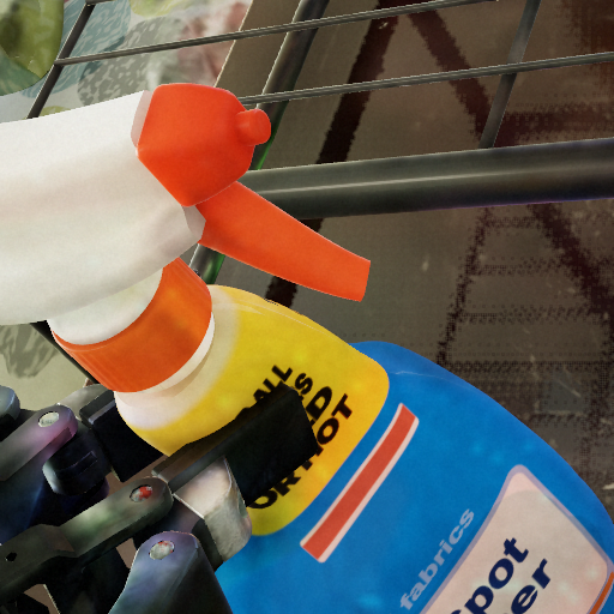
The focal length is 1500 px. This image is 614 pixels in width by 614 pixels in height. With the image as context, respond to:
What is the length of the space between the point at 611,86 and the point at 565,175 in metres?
0.240

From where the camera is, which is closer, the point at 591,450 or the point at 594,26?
the point at 591,450

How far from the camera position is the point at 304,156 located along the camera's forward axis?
67.3 cm

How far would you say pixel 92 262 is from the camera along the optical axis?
300 mm

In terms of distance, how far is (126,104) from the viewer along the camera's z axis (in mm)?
279

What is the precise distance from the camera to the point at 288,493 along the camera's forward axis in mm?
360

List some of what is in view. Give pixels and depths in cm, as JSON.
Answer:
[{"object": "black shoe rack", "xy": [486, 179], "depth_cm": 38.9}]

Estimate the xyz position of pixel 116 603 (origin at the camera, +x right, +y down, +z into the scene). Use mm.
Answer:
(-38, 60, 302)

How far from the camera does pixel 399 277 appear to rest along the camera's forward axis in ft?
1.964

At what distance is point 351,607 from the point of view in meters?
0.374

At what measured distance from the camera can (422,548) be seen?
38.2 cm

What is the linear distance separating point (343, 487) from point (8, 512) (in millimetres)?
81

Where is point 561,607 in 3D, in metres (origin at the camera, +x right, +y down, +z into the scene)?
(0.072, 0.085, 0.424)

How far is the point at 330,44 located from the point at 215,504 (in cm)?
42.2

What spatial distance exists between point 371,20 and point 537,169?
34.3cm

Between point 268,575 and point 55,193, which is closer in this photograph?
point 55,193

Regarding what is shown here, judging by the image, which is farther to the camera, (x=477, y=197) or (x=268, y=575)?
(x=477, y=197)

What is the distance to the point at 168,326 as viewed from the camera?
0.322m
